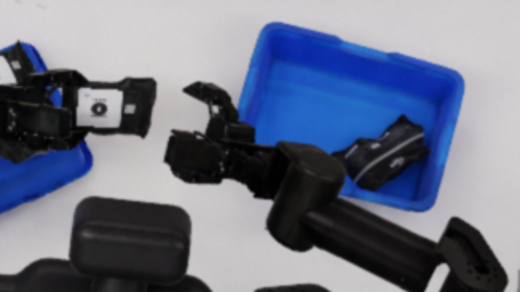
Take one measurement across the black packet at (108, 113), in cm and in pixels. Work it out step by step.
True size ≈ 7.9 cm
Opposite edges: (108, 81), (108, 135)
Size in pixels = 135 − 81 = 54 px
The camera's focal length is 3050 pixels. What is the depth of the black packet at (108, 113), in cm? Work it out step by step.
Distance = focal length × true size ÷ size in pixels = 3050 × 7.9 ÷ 54 = 446.2 cm
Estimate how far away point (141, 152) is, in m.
4.599
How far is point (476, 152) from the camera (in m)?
4.625
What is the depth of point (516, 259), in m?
4.567
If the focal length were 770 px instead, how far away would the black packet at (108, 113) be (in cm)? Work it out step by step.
Distance = focal length × true size ÷ size in pixels = 770 × 7.9 ÷ 54 = 112.6 cm
